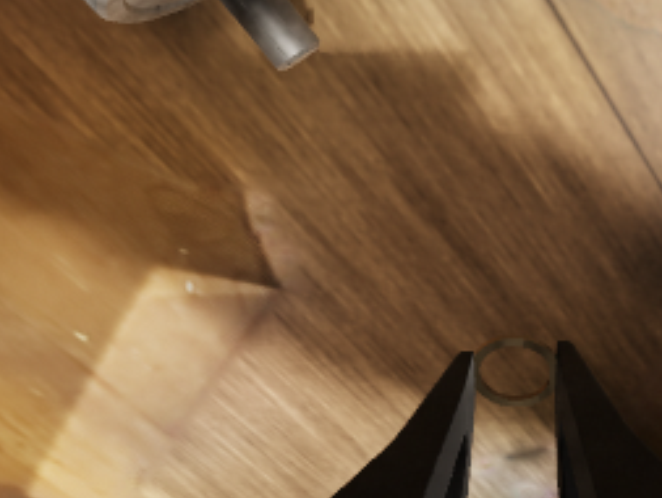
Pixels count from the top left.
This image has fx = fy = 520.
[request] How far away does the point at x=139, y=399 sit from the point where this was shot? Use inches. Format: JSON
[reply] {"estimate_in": 10.2}
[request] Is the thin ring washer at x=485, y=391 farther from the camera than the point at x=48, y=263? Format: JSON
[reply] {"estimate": false}
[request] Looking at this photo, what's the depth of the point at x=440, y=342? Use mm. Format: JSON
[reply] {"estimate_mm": 195}
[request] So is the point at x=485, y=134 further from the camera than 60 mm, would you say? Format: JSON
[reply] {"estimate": true}
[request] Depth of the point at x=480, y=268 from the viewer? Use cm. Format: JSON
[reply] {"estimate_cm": 17.3}
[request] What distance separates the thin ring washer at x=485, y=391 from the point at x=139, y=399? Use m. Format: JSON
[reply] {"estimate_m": 0.176}
